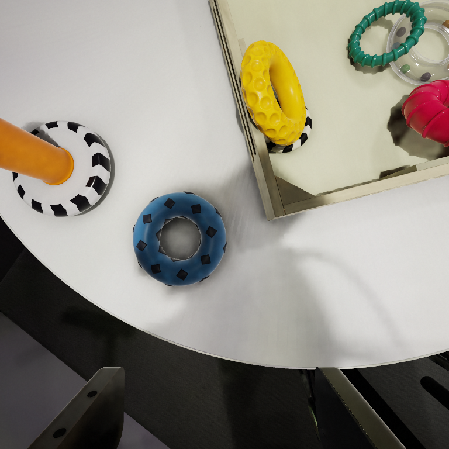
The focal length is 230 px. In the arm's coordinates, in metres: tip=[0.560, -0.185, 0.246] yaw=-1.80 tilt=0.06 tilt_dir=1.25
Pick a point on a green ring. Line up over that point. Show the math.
Green ring: at (415, 13)
Spot straight below the gripper: (232, 281)
Error right in the image ≈ 0.170 m
Error up in the image ≈ 0.255 m
Image right, in the arm's axes = (cos(yaw), sin(yaw)) = (cos(-1.80), sin(-1.80)) = (-0.227, -0.974)
Image up, in the arm's axes = (-sin(yaw), cos(yaw)) = (0.974, -0.227)
Move = error right × image right + error up × image up = 0.170 × (-0.227, -0.974) + 0.255 × (0.974, -0.227) = (0.210, -0.223) m
Goal = tip + move = (0.560, -0.185) + (0.210, -0.223) = (0.770, -0.408) m
Distance to move = √(0.210² + (-0.223)²) = 0.306 m
Lined up before moving (within 0.02 m)? 0.306 ≥ 0.02, so no
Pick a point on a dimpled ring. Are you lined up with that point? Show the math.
Dimpled ring: at (272, 64)
Spot straight below the gripper: (232, 281)
Error right in the image ≈ 0.036 m
Error up in the image ≈ 0.196 m
Image right, in the arm's axes = (cos(yaw), sin(yaw)) = (cos(-1.80), sin(-1.80)) = (-0.227, -0.974)
Image up, in the arm's axes = (-sin(yaw), cos(yaw)) = (0.974, -0.227)
Move = error right × image right + error up × image up = 0.036 × (-0.227, -0.974) + 0.196 × (0.974, -0.227) = (0.183, -0.080) m
Goal = tip + move = (0.560, -0.185) + (0.183, -0.080) = (0.743, -0.265) m
Distance to move = √(0.183² + (-0.080)²) = 0.200 m
Lined up (within 0.02 m)? 0.200 ≥ 0.02, so no
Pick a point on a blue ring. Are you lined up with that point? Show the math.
Blue ring: at (148, 232)
Spot straight below the gripper: (232, 281)
Error right in the image ≈ -0.082 m
Error up in the image ≈ 0.053 m
Image right, in the arm's axes = (cos(yaw), sin(yaw)) = (cos(-1.80), sin(-1.80)) = (-0.227, -0.974)
Image up, in the arm's axes = (-sin(yaw), cos(yaw)) = (0.974, -0.227)
Move = error right × image right + error up × image up = -0.082 × (-0.227, -0.974) + 0.053 × (0.974, -0.227) = (0.070, 0.068) m
Goal = tip + move = (0.560, -0.185) + (0.070, 0.068) = (0.630, -0.117) m
Distance to move = √(0.070² + 0.068²) = 0.098 m
Lined up (within 0.02 m)? 0.098 ≥ 0.02, so no
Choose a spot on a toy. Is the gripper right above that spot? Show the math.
Toy: at (73, 176)
Spot straight below the gripper: (232, 281)
Error right in the image ≈ -0.163 m
Error up in the image ≈ 0.110 m
Image right, in the arm's axes = (cos(yaw), sin(yaw)) = (cos(-1.80), sin(-1.80)) = (-0.227, -0.974)
Image up, in the arm's axes = (-sin(yaw), cos(yaw)) = (0.974, -0.227)
Move = error right × image right + error up × image up = -0.163 × (-0.227, -0.974) + 0.110 × (0.974, -0.227) = (0.144, 0.134) m
Goal = tip + move = (0.560, -0.185) + (0.144, 0.134) = (0.704, -0.051) m
Distance to move = √(0.144² + 0.134²) = 0.197 m
Lined up (within 0.02 m)? 0.197 ≥ 0.02, so no
